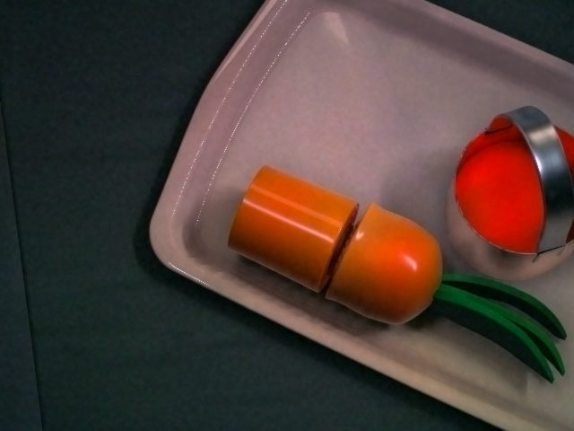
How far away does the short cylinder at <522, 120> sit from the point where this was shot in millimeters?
586
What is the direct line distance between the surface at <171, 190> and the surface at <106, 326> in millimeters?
59
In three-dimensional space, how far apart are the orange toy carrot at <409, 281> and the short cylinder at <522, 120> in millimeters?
72
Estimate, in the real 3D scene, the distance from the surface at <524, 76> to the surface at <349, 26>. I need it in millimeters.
76
